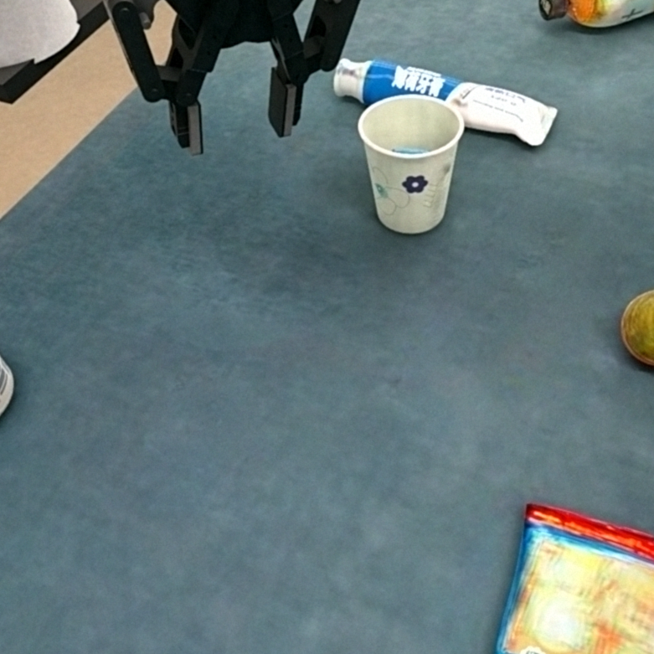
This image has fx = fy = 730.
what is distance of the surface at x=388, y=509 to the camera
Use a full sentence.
The camera's distance to the surface at x=388, y=509 comes out to 426 mm.

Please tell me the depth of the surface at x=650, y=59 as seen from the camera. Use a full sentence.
In this image, the depth of the surface at x=650, y=59 is roughly 684 mm.

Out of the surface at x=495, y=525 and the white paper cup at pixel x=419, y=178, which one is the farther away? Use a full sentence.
Of the surface at x=495, y=525 and the white paper cup at pixel x=419, y=178, the one with the larger depth is the white paper cup at pixel x=419, y=178.

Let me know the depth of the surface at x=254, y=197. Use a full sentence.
The distance between the lens and the surface at x=254, y=197 is 610 mm.

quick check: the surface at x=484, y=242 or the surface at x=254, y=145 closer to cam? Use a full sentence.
Comparing the surface at x=484, y=242 and the surface at x=254, y=145, the smaller distance from the camera belongs to the surface at x=484, y=242.

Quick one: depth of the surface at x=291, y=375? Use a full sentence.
The surface at x=291, y=375 appears at a camera distance of 492 mm.

